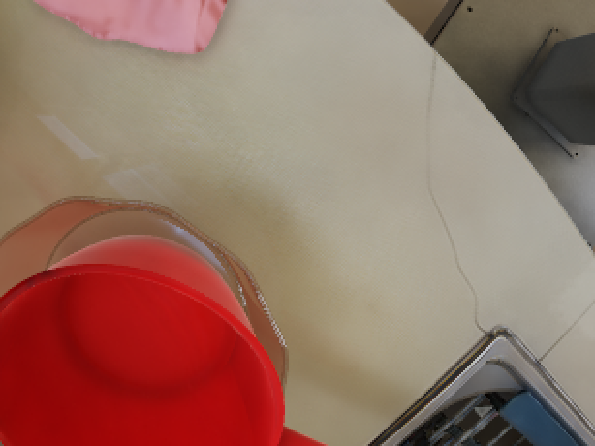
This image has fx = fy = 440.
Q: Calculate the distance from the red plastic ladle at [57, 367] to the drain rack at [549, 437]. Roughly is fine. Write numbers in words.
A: forty-seven centimetres
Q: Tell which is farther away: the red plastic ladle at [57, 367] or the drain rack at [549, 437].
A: the drain rack
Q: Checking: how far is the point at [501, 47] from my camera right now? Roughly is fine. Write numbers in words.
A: sixty-nine centimetres
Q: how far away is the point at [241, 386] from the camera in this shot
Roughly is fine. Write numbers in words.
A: twenty-eight centimetres
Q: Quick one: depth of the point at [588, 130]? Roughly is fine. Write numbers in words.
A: sixty-two centimetres
